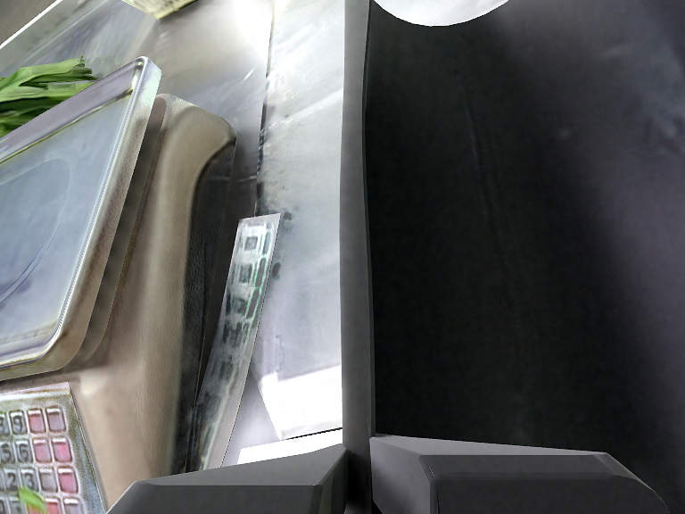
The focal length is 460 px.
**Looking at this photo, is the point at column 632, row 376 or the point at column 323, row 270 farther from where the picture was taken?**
the point at column 323, row 270

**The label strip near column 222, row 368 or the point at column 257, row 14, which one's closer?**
the label strip near column 222, row 368

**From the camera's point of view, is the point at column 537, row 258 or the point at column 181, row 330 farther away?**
the point at column 181, row 330

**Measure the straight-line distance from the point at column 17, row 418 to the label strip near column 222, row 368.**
14.1 cm

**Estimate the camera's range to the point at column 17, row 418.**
31.3 cm

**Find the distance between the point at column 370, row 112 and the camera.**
21.1 cm

